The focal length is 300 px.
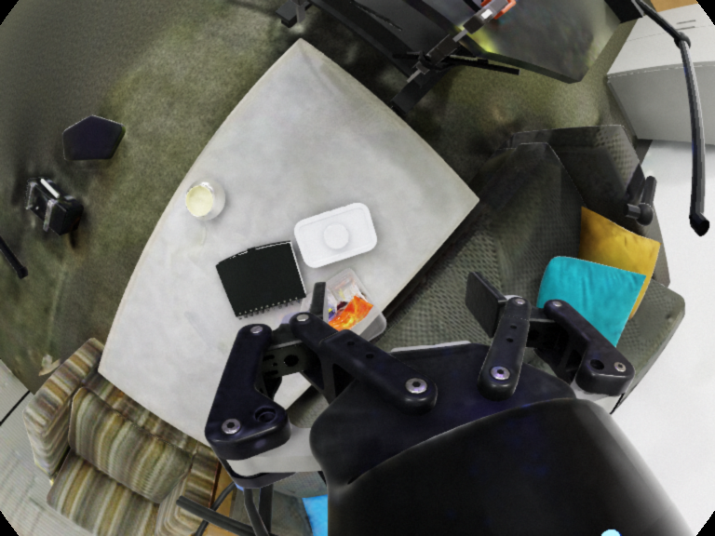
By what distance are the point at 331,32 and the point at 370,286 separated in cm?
92.5

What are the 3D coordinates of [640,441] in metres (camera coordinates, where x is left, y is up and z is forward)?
(-0.930, -0.569, 0.533)

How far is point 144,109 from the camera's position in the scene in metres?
0.826

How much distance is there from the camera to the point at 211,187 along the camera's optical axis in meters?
0.527

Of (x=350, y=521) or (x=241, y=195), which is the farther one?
(x=241, y=195)

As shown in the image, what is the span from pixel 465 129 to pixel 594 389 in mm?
1167

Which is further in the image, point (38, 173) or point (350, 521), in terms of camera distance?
point (38, 173)

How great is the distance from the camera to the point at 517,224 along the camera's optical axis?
2.324 ft

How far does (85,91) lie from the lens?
2.388 feet

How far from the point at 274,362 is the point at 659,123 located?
6.446 ft

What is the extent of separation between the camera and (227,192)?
0.578 metres

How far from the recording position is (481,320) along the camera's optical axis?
14.6 centimetres

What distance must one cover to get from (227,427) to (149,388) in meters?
0.933

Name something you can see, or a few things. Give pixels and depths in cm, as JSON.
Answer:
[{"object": "white lid", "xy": [317, 249], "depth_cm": 60.9}, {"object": "silver candle jar", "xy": [204, 201], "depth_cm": 53.4}, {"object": "black spiral notebook", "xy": [252, 272], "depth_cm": 61.6}]

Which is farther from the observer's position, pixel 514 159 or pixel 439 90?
pixel 439 90

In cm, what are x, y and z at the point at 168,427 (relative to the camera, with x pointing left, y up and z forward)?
(85.4, -71.9, 101.7)

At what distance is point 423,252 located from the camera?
0.679 m

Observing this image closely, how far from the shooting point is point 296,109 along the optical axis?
1.786 ft
